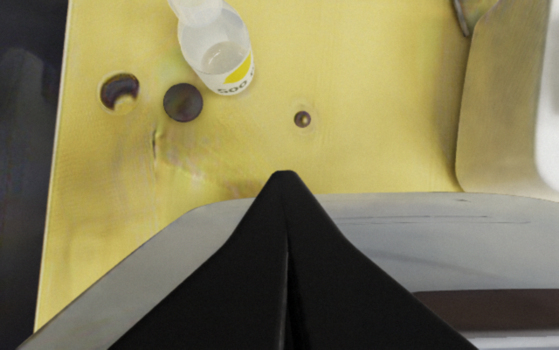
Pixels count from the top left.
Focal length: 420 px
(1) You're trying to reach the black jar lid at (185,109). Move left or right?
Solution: Left.
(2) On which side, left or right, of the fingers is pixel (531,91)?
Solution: Right.
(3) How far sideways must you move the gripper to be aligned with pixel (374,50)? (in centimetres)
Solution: Right: 11.0 cm.
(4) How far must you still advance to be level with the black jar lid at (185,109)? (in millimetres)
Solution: 361 mm.
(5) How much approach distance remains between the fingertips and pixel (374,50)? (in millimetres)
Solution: 409 mm.
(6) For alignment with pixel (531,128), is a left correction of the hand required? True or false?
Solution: False.
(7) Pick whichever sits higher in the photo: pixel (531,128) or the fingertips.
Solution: Pixel (531,128).
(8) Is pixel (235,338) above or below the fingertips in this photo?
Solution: Below.
